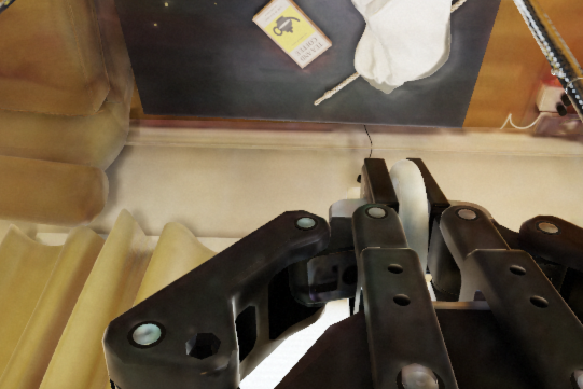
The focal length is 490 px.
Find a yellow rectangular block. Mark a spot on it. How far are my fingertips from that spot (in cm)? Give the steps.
Where the fingertips would meet: pixel (390, 184), depth ≈ 16.9 cm
Yellow rectangular block: pixel (291, 28), depth ≈ 116.8 cm
Forward = object depth - fingertip depth = 116.8 - 16.9 = 99.9 cm
Right of the fingertips ≈ -6.0 cm
Down from the fingertips ≈ -35.4 cm
Total distance = √(forward² + right² + down²) = √(99.9² + (-6.0)² + (-35.4)²) = 106.2 cm
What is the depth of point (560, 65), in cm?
54.3
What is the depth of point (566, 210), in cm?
164.6
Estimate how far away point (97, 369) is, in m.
1.088
